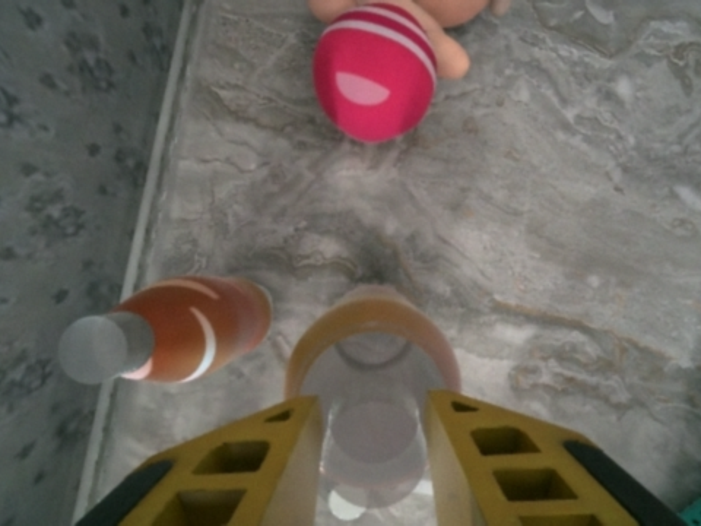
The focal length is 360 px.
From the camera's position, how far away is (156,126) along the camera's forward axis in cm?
37.2

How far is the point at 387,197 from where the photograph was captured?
0.296 meters

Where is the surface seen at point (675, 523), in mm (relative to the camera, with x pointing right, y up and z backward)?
(41, -33, -41)

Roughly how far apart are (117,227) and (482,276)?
0.325m

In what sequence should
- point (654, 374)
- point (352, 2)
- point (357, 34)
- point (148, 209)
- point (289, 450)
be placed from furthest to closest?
point (148, 209) → point (654, 374) → point (352, 2) → point (357, 34) → point (289, 450)

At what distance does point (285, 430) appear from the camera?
0.073 meters

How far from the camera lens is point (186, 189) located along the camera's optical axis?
12.11 inches

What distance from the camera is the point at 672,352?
272 millimetres

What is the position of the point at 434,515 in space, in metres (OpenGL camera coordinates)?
(0.069, -0.202, -0.280)

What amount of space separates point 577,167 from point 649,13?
15.5cm

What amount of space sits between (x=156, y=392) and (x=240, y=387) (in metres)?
0.065

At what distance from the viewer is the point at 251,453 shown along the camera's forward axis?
0.237 ft

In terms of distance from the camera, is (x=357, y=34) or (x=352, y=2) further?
(x=352, y=2)

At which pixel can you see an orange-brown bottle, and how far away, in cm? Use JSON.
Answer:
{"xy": [173, 349], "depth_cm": 16.6}

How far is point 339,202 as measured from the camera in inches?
11.74

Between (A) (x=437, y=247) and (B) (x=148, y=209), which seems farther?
(B) (x=148, y=209)

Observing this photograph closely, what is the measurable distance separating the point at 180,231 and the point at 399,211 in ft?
0.588

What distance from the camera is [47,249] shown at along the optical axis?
28.0cm
